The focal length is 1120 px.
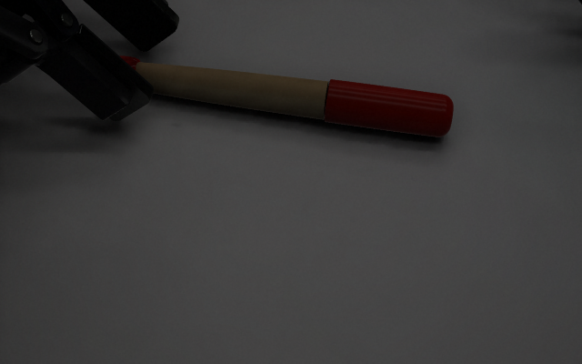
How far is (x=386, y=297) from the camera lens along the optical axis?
0.368m

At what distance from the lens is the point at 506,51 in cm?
46.7

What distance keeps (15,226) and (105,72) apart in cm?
6.3

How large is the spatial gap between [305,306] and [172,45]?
144mm

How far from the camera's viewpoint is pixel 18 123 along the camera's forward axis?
0.416 meters

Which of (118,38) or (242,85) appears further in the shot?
(118,38)

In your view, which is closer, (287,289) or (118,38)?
(287,289)

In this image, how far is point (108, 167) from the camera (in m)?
0.403

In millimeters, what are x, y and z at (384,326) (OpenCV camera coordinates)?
(30, 46, 359)

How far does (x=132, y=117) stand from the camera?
423 millimetres

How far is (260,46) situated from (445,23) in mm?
82

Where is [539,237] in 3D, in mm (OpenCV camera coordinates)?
(87, 20, 391)

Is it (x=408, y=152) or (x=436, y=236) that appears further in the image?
(x=408, y=152)

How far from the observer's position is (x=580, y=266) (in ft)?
1.256

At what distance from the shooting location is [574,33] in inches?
18.87

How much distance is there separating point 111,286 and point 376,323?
0.285 feet

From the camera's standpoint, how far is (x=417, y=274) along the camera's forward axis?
14.78 inches
